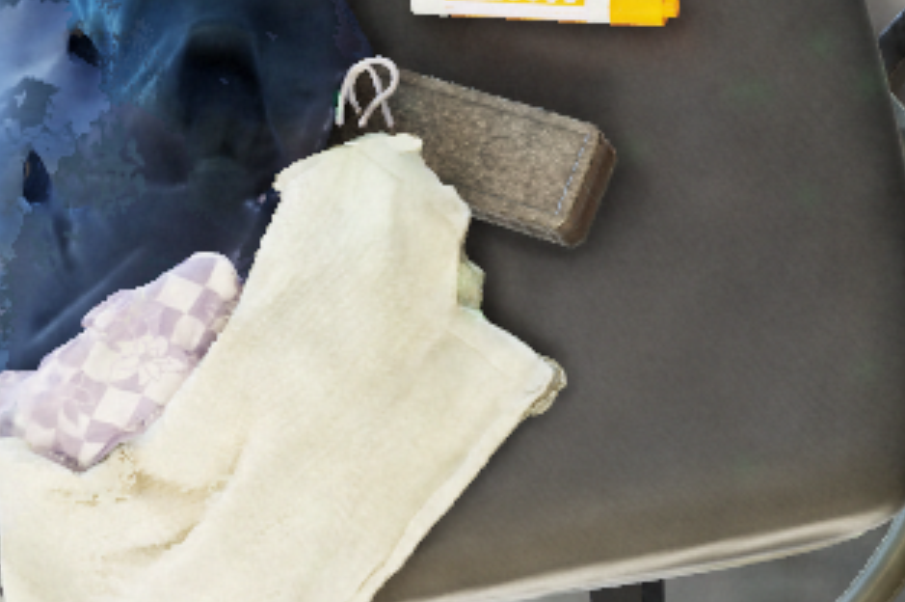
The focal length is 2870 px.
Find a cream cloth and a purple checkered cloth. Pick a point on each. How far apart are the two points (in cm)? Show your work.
Cream cloth: at (264, 435), depth: about 117.7 cm
Purple checkered cloth: at (174, 334), depth: about 117.9 cm
Difference across the image: about 5.5 cm
Depth difference = 117.9 - 117.7 = 0.2 cm
Straight-line distance = sqrt(difference across the image^2 + depth difference^2) = sqrt(5.5^2 + 0.2^2) = 5.5 cm
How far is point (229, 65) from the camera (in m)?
1.28
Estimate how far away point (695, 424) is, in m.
1.20
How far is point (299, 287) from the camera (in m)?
1.19
